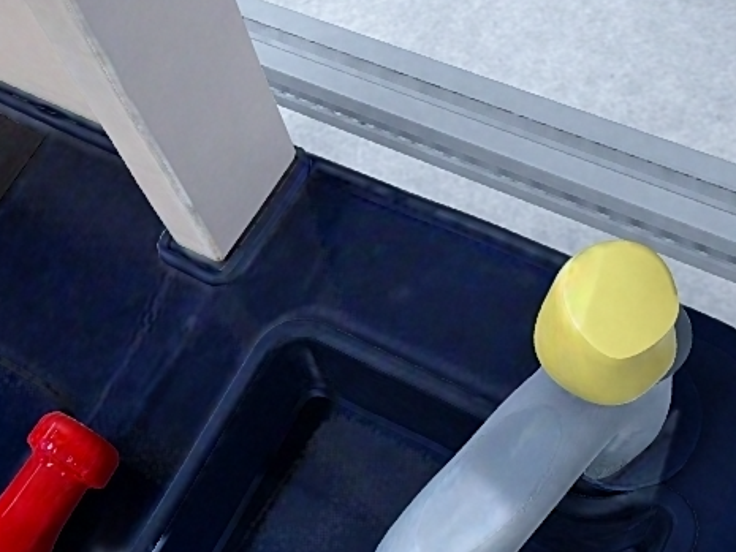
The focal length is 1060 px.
Q1. What's the distance to the spot at pixel x=258, y=426 from the camera position? Give it in mm.
A1. around 219 millimeters

Q2. What's the distance to the tap at x=595, y=426 from the camera position? Give it in mm.
A2. around 164 millimeters

Q3. What's the distance to the spot at pixel x=713, y=380 from the camera position? Give it in mm.
A3. around 202 millimeters

Q4. What's the distance to the spot at pixel x=32, y=549 from the camera position? Give it in mm.
A4. around 183 millimeters

Q5. What's the distance to the spot at pixel x=119, y=174 from the camera position? Give it in mm.
A5. around 236 millimeters

Q6. What's the distance to the spot at pixel x=526, y=453 from the camera position? Give it in mm.
A6. around 160 millimeters

